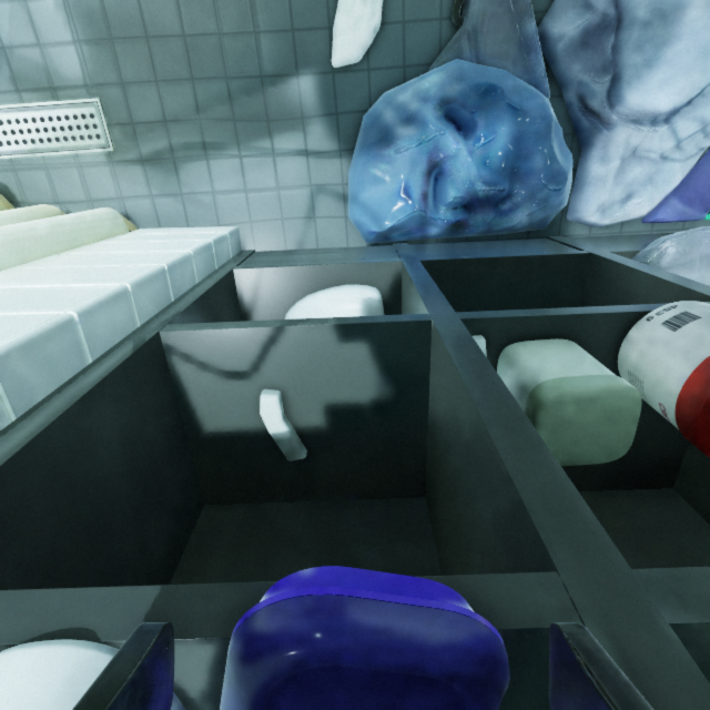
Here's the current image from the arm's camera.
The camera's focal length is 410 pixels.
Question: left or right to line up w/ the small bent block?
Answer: left

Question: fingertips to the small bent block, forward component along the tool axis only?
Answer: 264 mm

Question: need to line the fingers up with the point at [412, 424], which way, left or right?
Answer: right

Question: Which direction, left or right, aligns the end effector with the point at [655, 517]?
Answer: right

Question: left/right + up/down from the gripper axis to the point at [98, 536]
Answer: left by 164 mm, down by 49 mm

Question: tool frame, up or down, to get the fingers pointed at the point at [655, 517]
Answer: down

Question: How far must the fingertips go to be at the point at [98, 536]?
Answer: 229 mm

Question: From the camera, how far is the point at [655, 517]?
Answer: 391 mm

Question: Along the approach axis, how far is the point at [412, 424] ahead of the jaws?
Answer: 283 mm

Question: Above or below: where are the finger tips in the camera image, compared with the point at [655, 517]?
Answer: below

